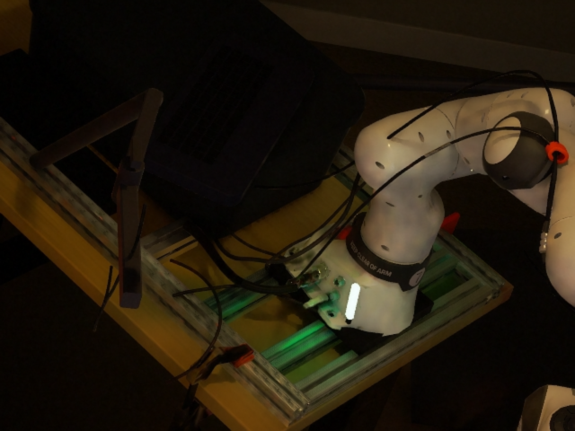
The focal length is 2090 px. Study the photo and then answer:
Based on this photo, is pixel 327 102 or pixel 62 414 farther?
pixel 62 414

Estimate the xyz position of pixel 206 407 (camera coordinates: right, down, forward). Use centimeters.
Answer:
(-12.1, 28.6, 311.2)

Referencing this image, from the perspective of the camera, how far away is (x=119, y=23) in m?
3.34

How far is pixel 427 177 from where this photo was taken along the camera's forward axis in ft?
9.69

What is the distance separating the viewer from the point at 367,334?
3165 millimetres

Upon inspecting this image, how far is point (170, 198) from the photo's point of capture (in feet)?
10.82

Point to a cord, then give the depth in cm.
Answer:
(275, 290), 314.5 cm

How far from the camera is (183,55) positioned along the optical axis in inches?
131.04

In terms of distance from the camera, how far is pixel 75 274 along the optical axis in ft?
10.49

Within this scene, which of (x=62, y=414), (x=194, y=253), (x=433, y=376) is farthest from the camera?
(x=433, y=376)

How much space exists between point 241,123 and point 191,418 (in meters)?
0.46

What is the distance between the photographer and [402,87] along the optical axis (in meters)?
3.54

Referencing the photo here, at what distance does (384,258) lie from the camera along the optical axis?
10.154ft

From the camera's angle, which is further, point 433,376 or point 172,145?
point 433,376

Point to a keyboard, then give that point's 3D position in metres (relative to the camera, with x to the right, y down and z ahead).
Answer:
(222, 133), at (-0.099, -0.125, 3.173)

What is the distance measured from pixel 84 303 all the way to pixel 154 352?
3.407 ft

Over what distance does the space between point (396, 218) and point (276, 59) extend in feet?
1.43

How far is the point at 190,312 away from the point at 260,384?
0.16 meters

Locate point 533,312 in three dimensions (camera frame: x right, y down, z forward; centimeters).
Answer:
(52.4, 20.6, 445.1)
